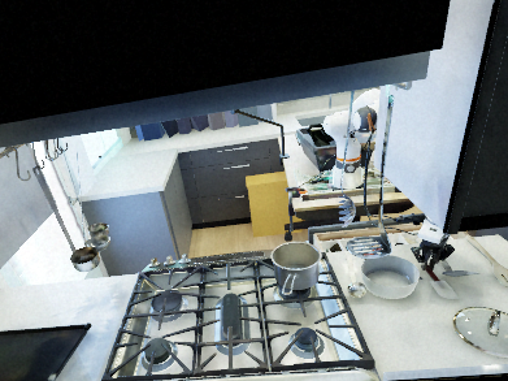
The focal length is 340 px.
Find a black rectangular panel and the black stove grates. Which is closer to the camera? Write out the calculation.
Black rectangular panel: at (48, 354), depth ≈ 114.0 cm
Black stove grates: at (369, 364), depth ≈ 89.0 cm
Depths: 89.0 < 114.0
Closer: black stove grates
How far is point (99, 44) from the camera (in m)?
0.445
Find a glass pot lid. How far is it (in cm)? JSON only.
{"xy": [498, 338], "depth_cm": 90.8}
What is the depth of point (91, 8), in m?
0.424
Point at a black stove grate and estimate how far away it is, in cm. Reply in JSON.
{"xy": [228, 371], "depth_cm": 93.5}
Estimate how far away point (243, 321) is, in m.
1.164
